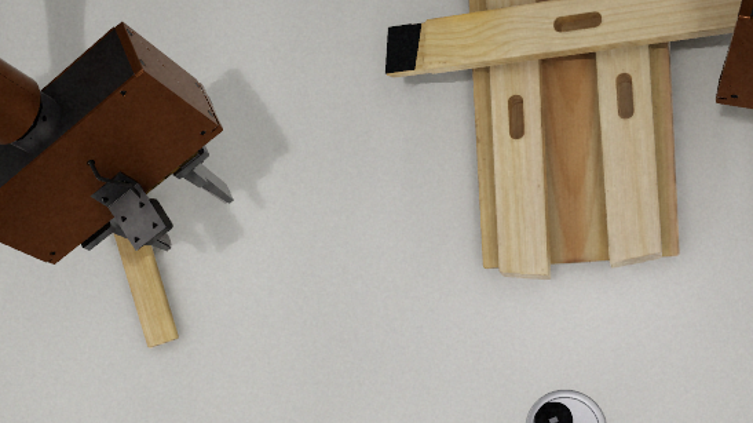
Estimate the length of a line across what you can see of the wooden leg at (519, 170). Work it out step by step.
True size ~ 3.5 cm
Opposite edges: (494, 171), (546, 169)
Size in the image = sqrt((546 - 494)**2 + (171 - 169)**2) = 52 px
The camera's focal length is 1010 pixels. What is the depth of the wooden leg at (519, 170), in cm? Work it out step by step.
Distance from the camera = focal length * true size / size in the image = 1010 * 3.5 / 52 = 68.0 cm
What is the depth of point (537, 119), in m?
0.696
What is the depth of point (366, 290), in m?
0.794
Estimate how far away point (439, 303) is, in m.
0.775
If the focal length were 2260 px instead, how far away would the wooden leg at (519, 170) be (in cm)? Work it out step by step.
Distance from the camera = focal length * true size / size in the image = 2260 * 3.5 / 52 = 152.1 cm
